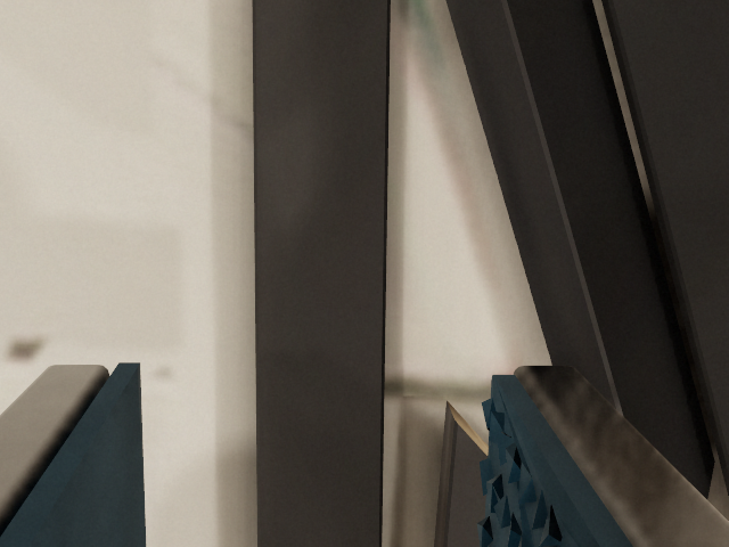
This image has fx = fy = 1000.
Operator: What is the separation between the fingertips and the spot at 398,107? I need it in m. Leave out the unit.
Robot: 0.073
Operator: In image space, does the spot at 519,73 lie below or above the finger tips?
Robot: above
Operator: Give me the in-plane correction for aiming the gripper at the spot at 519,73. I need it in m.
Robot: 0.028 to the right, 0.037 up
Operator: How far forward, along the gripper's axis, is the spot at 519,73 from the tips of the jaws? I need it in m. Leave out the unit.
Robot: 0.048
